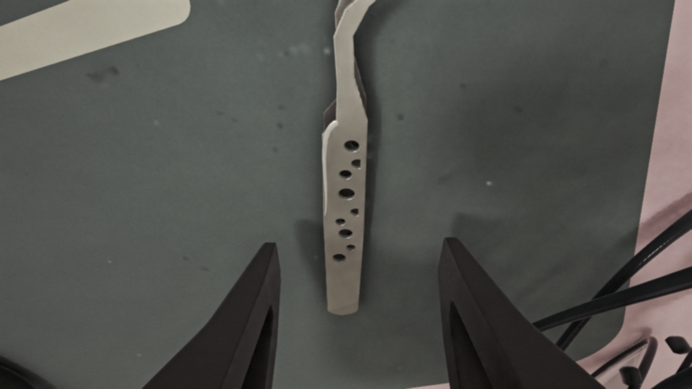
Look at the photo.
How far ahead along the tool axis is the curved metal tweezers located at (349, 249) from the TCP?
Counting only the direction the gripper points, the curved metal tweezers are ahead of the jaw tips by 1.0 cm.

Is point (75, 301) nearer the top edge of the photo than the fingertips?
No.

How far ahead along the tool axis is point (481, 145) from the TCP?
Counting only the direction the gripper points, point (481, 145) is ahead of the jaw tips by 1.6 cm.

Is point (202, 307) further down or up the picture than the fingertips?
Point (202, 307) is further down in the picture.

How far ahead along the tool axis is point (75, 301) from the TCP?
Counting only the direction the gripper points, point (75, 301) is ahead of the jaw tips by 1.7 cm.

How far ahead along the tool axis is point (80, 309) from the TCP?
Counting only the direction the gripper points, point (80, 309) is ahead of the jaw tips by 1.7 cm.

